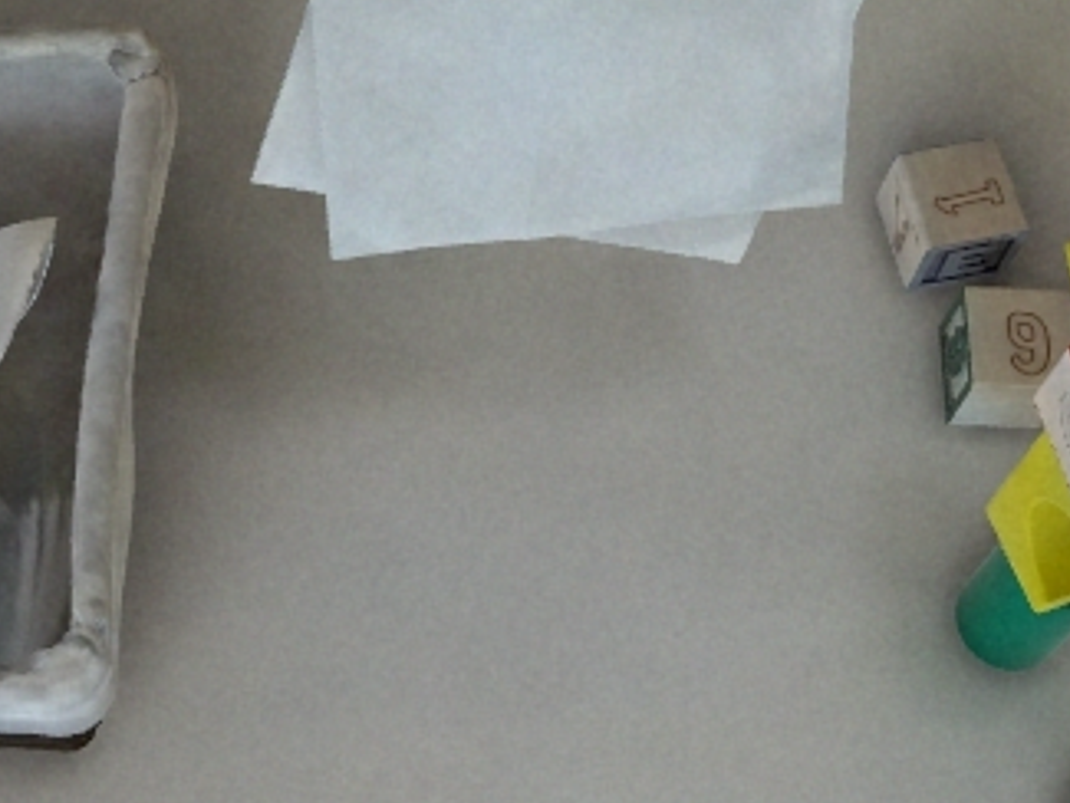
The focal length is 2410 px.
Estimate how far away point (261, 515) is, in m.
0.66
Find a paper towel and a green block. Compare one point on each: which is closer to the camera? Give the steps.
Paper towel: at (650, 8), depth ≈ 53.5 cm
Green block: at (1018, 633), depth ≈ 61.4 cm
Depths: 53.5 < 61.4
Closer: paper towel
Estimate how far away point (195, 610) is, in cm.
64.4
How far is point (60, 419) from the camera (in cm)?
65.6
